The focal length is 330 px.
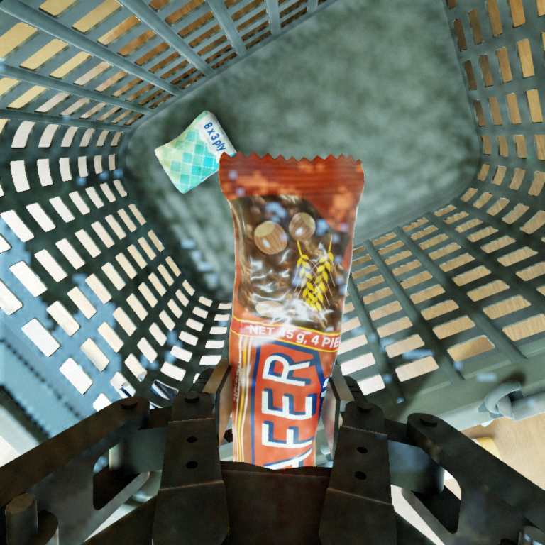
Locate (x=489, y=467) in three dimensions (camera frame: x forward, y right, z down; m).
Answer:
(0.082, 0.054, 0.048)

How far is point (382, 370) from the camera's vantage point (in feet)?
0.76

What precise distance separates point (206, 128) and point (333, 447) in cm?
30.8

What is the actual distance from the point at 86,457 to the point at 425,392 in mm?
189

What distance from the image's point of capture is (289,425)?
13.5cm

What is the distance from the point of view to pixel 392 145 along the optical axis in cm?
35.9

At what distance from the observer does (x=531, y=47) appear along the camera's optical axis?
0.776ft

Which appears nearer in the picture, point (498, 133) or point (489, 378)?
point (489, 378)

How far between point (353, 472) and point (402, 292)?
237mm

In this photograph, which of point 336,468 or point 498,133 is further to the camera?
point 498,133

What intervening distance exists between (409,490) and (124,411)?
0.292ft

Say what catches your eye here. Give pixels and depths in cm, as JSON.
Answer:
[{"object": "red packet", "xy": [281, 402], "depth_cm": 13.6}, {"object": "grey plastic basket", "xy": [379, 84], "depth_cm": 33.6}]

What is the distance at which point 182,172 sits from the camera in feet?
1.13

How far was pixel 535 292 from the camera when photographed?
223 millimetres

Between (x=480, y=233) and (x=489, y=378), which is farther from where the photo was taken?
(x=480, y=233)

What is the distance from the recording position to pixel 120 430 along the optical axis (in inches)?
3.65

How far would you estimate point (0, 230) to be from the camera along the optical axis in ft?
0.73

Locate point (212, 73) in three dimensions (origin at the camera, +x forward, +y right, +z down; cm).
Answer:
(32.1, -5.8, -19.2)
